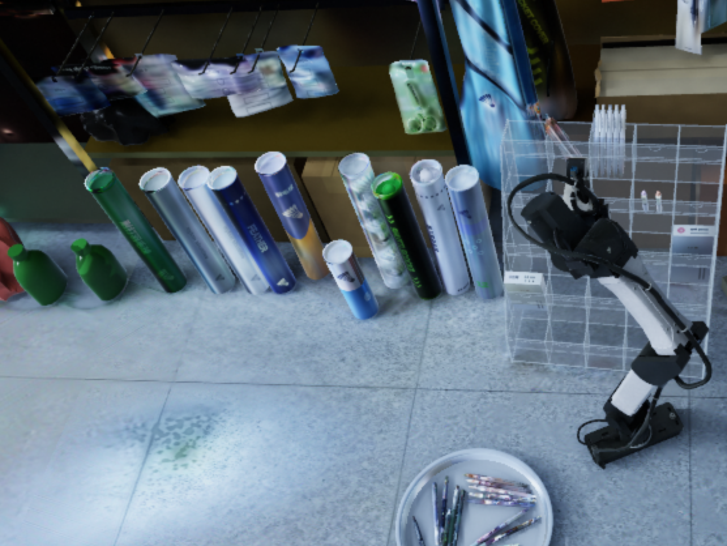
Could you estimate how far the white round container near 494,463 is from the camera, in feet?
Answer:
~6 ft
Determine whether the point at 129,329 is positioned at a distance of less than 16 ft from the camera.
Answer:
yes
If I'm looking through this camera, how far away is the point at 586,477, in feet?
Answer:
~6 ft
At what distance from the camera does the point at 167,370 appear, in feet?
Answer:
~7 ft
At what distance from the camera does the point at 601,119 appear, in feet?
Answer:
~5 ft
